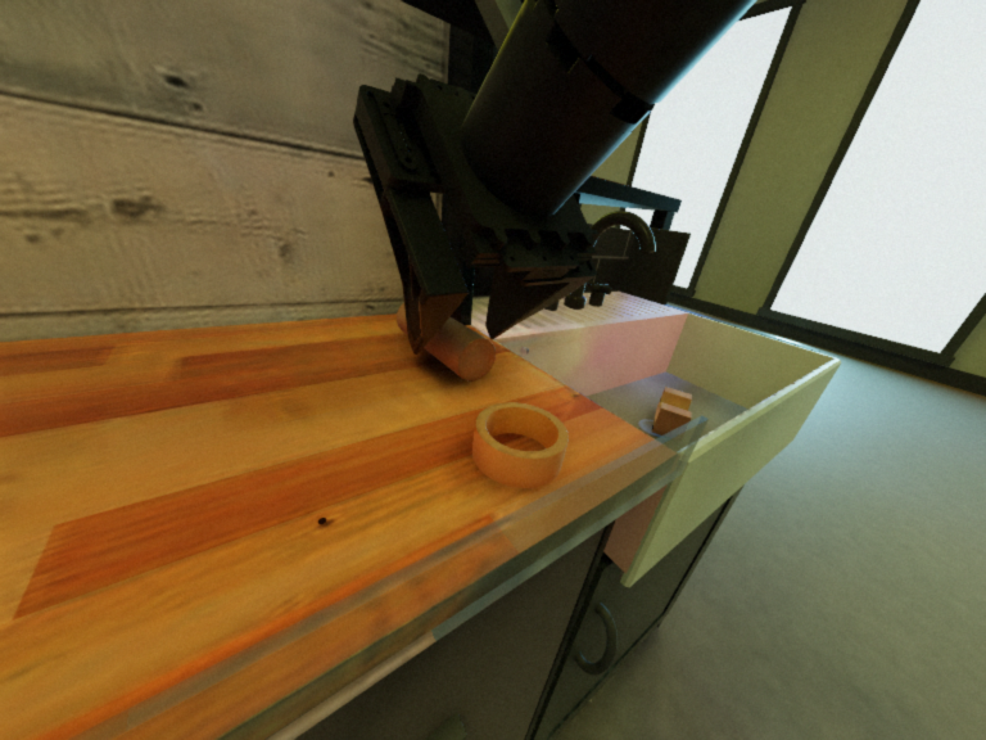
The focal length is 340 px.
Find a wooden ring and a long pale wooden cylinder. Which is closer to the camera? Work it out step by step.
Wooden ring: at (520, 468), depth ≈ 13.3 cm
Long pale wooden cylinder: at (460, 357), depth ≈ 19.9 cm
Comparison: 13.3 < 19.9
Closer: wooden ring
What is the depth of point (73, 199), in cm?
18.3
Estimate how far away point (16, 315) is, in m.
0.188
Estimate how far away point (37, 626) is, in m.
0.080
